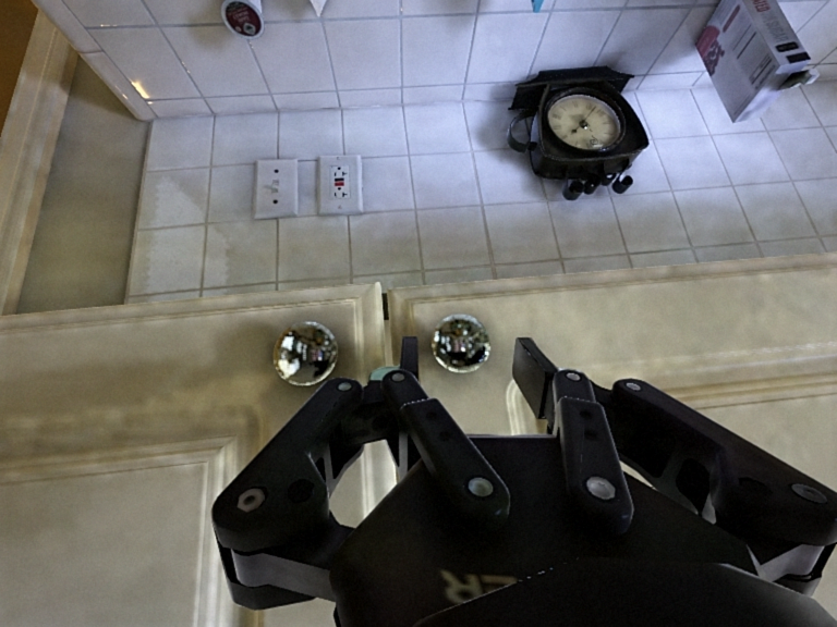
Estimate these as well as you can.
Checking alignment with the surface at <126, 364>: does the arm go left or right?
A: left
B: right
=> A: left
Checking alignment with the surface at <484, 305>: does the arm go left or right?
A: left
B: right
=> B: right
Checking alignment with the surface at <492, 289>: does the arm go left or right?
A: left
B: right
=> B: right
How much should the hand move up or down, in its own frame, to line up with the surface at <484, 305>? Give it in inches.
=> up 0.5 inches
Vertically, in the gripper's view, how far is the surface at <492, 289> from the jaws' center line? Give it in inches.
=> up 0.7 inches
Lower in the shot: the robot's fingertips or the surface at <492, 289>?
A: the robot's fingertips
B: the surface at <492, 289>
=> A: the robot's fingertips
